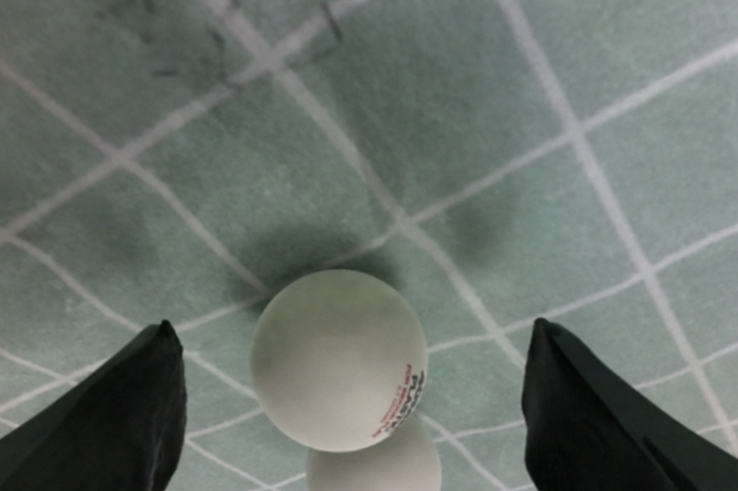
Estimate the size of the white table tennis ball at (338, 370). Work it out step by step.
Actual size ≈ 3.8 cm
Edge pixels: (338, 270), (338, 452)
Apparent size = 452 - 270 = 182 px
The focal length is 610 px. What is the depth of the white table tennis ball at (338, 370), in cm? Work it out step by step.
Distance from the camera = focal length * actual size / apparent size = 610 * 3.8 / 182 = 12.7 cm
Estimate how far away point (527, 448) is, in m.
0.118
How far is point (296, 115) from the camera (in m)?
0.116
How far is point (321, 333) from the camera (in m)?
0.120
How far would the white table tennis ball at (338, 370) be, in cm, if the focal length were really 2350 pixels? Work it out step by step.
Distance from the camera = focal length * actual size / apparent size = 2350 * 3.8 / 182 = 49.1 cm
